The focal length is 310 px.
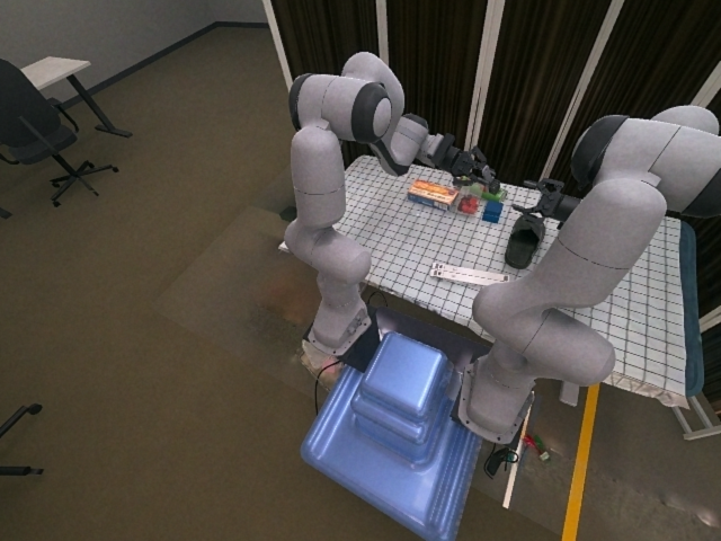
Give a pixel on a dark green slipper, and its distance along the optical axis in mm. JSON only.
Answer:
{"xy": [532, 239], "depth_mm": 1164}

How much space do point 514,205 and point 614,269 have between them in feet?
1.904

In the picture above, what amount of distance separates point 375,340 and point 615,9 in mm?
1578

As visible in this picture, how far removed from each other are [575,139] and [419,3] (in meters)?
0.980

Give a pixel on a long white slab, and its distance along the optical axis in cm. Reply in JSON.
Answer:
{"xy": [486, 277], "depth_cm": 107.8}

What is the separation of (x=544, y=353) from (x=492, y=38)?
120.9cm

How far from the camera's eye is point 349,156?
184.6 cm

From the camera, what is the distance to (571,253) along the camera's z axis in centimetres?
47.7

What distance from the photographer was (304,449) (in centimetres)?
115.9

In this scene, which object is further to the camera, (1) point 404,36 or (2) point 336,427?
(1) point 404,36

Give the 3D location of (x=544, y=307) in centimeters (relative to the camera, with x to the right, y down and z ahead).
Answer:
(31.3, 6.2, 53.5)

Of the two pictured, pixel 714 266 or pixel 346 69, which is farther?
pixel 714 266

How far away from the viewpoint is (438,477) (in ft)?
3.500

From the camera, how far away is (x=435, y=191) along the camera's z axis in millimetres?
1326

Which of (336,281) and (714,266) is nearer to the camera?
(336,281)

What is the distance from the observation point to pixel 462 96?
1.397 m

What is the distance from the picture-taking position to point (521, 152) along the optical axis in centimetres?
167.8

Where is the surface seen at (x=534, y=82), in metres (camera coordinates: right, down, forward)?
(0.764, -0.823, 1.381)

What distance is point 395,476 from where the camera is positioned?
108.4cm
